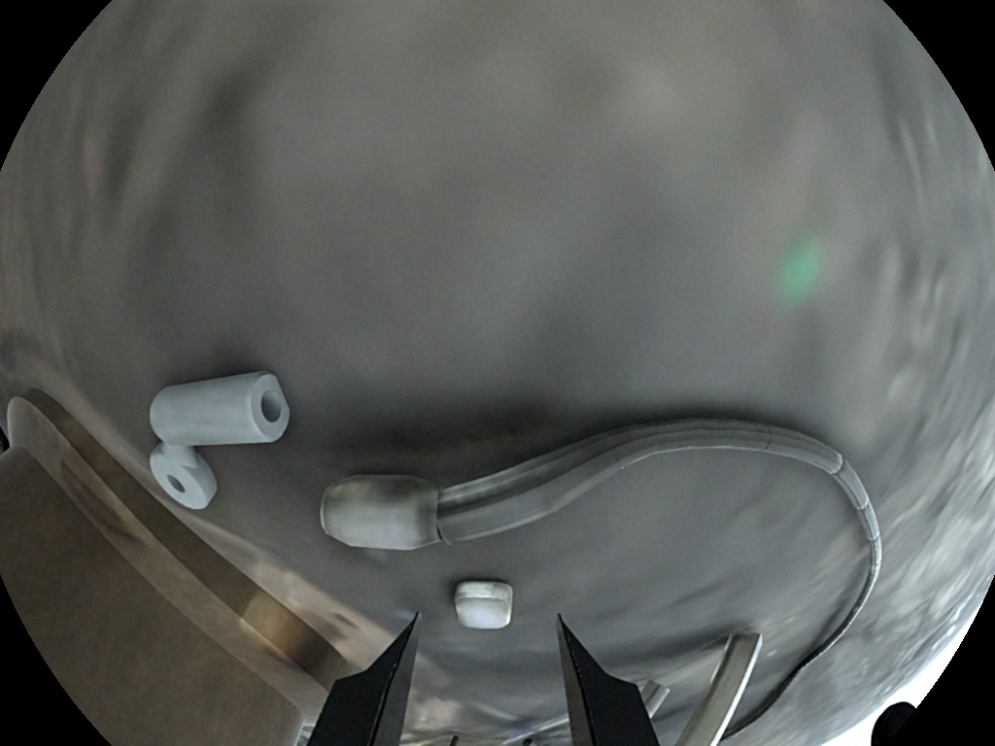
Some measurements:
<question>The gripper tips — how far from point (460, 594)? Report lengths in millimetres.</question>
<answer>That's about 12 mm.</answer>
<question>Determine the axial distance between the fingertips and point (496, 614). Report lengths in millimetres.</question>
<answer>9 mm more.</answer>
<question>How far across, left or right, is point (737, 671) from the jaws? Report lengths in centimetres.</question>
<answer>Roughly 12.9 cm right for point (737, 671).</answer>
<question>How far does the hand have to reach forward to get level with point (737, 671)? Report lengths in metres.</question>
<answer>Looks like 0.024 m.</answer>
